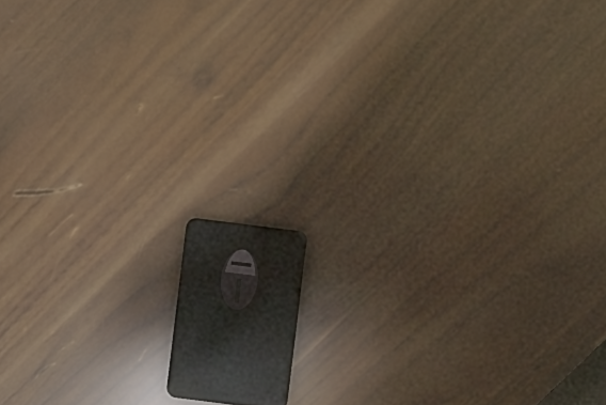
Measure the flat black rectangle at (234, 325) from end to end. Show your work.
True size: about 9.8 cm
Edges: (225, 403), (247, 224)
Size in pixels = sqrt((247 - 225)^2 + (403 - 224)^2) = 180 px
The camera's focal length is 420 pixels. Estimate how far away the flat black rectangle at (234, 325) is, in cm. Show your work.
Distance = focal length * true size / size in pixels = 420 * 9.8 / 180 = 22.9 cm
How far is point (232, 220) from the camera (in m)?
0.24
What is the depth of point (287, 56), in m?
0.23
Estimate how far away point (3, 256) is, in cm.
23.7
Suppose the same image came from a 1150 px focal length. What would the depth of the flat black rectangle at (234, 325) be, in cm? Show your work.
Distance = focal length * true size / size in pixels = 1150 * 9.8 / 180 = 62.6 cm
